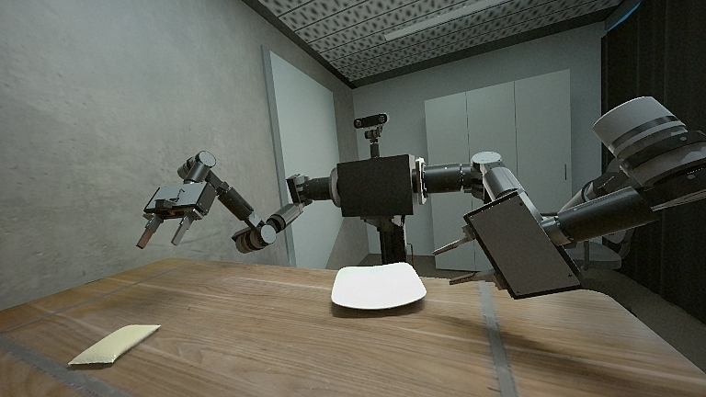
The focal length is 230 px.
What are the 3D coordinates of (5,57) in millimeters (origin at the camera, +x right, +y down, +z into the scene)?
(-1062, -432, 698)

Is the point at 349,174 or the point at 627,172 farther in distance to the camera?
the point at 349,174

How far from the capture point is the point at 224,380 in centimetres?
33.6

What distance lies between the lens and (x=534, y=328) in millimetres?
379

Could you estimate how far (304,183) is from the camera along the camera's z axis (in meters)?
1.179

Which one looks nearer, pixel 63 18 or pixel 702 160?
pixel 702 160

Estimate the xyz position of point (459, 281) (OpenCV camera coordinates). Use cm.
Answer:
(19.0, 14.9, 40.9)

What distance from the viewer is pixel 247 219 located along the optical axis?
0.832m

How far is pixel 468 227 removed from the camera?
14.77 inches

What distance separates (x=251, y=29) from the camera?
1609 millimetres

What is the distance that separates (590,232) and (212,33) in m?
1.834

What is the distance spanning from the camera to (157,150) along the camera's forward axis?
104.4 centimetres

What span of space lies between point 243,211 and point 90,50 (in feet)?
2.848

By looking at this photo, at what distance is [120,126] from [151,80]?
0.881ft

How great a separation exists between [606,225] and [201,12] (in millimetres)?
1871

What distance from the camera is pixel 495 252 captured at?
1.144ft

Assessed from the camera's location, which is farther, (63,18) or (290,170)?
(290,170)

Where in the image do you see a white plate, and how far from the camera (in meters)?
[369,288], 0.560 meters
